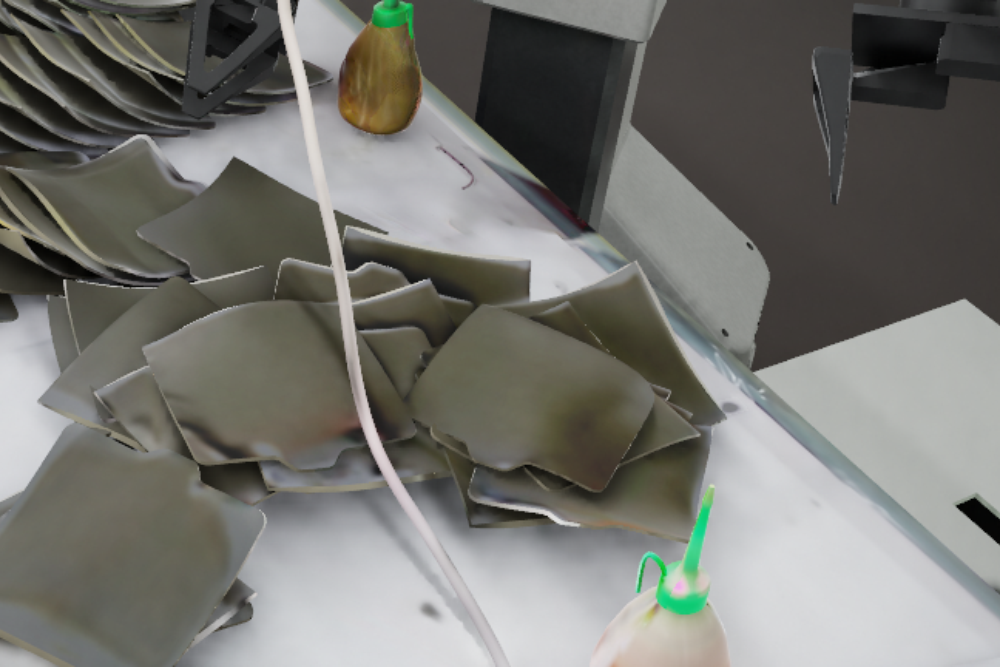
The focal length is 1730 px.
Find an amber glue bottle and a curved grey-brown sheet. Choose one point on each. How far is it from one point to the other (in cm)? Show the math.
Amber glue bottle: at (381, 110), depth ~ 132.0 cm
Curved grey-brown sheet: at (85, 314), depth ~ 105.2 cm
Offset across the image ~ 22.8 cm
Depth offset = 132.0 - 105.2 = 26.8 cm
Total distance = sqrt(offset across the image**2 + depth offset**2) = sqrt(22.8**2 + 26.8**2) = 35.2 cm
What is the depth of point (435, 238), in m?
1.242
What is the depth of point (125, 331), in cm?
104.1
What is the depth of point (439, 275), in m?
1.120
